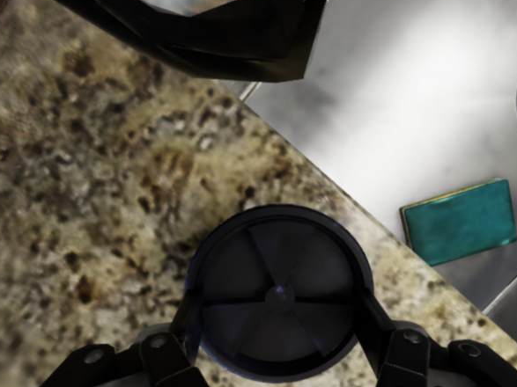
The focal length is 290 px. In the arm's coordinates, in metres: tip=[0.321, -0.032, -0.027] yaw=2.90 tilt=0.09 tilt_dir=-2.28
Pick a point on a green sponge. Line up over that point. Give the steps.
Green sponge: at (493, 227)
Where the gripper would land: (277, 273)
Gap right in the image ≈ 0.252 m
Gap up in the image ≈ -0.003 m
Image right, in the arm's axes = (cos(yaw), sin(yaw)) = (cos(2.90), sin(2.90)) = (-0.971, 0.239)
Image up, in the arm's axes = (-sin(yaw), cos(yaw)) = (-0.239, -0.971)
Move = gap right · image right + gap up · image up = 0.252 · (-0.971, 0.239) + (-0.003) · (-0.239, -0.971) = (-0.244, 0.063) m
Goal = tip + move = (0.321, -0.032) + (-0.244, 0.063) = (0.077, 0.031) m
Distance to move = √((-0.244)² + 0.063²) = 0.252 m
Lined up to begin with (within 0.02 m)? 0.252 ≥ 0.02, so no
